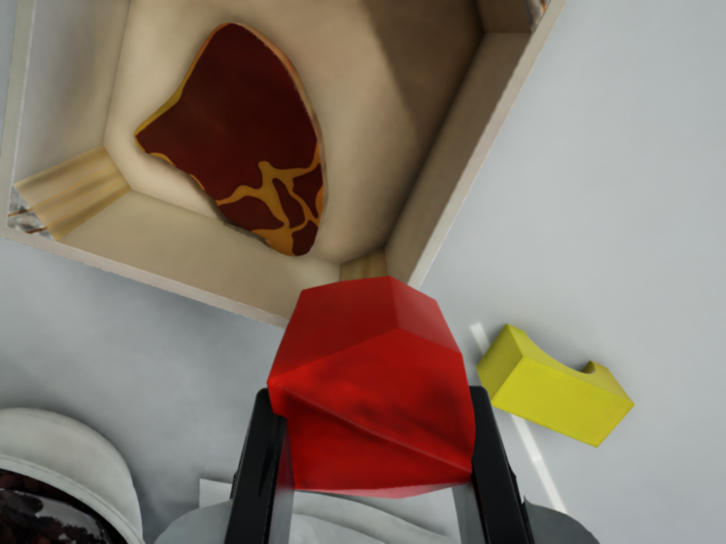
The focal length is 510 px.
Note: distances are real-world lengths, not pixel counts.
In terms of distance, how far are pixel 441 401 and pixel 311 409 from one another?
0.079 feet

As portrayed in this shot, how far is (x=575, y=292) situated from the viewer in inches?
9.55

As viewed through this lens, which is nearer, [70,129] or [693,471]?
[70,129]

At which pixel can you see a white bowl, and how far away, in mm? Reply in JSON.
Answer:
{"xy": [23, 444], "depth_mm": 230}

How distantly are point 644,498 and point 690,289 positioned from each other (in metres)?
0.14

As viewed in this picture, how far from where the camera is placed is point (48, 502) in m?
0.25

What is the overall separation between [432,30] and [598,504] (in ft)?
0.91

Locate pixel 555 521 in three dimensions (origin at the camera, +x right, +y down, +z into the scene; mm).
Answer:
(31, 40, 83)

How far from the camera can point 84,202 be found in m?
0.18

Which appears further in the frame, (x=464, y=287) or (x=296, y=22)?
(x=464, y=287)

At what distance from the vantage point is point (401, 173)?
213 millimetres

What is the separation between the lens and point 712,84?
20.3 centimetres

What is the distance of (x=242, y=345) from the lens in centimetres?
25.4

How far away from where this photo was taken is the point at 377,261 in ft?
0.71

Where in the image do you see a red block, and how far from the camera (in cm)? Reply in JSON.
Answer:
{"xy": [352, 365], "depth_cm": 9.9}

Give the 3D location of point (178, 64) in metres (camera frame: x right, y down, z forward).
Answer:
(-0.070, -0.078, 0.194)

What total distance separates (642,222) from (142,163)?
0.707 ft

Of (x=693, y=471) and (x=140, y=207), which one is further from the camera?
(x=693, y=471)

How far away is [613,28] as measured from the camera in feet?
0.64
